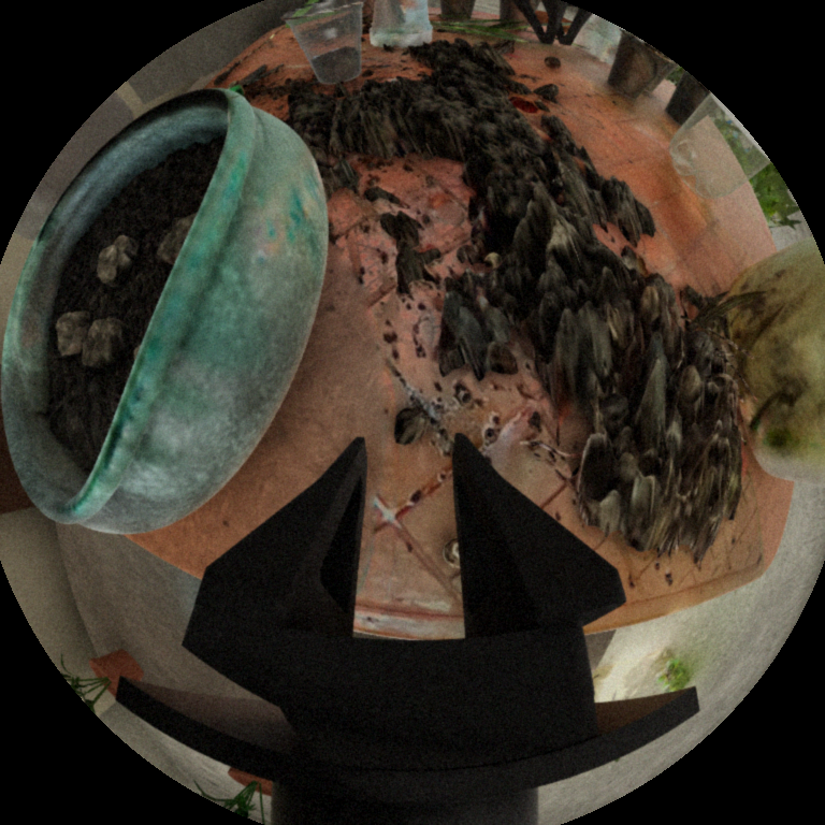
[request] How much more must the gripper move forward for its fingers to be level with the clear plastic cup at [332, 80]?
a) 0.481 meters
b) 0.230 meters
[reply] b
[request] How much more must the gripper move forward for its fingers to be level with the small clod at [410, 417]?
a) 0.025 meters
b) 0.006 meters
c) 0.013 meters
d) 0.003 meters
[reply] a
[request] How much more must the gripper move forward for its fingers to be level with the spot at pixel [319, 183]?
a) 0.071 meters
b) 0.101 meters
c) 0.049 meters
d) 0.143 meters
[reply] c
[request] How much more must the gripper move forward for its fingers to be level with the spot at pixel [236, 122]?
[reply] 0.019 meters
[request] How much more must the gripper move forward for its fingers to be level with the spot at pixel [488, 272]?
a) 0.171 meters
b) 0.082 meters
c) 0.118 meters
d) 0.248 meters
[reply] b
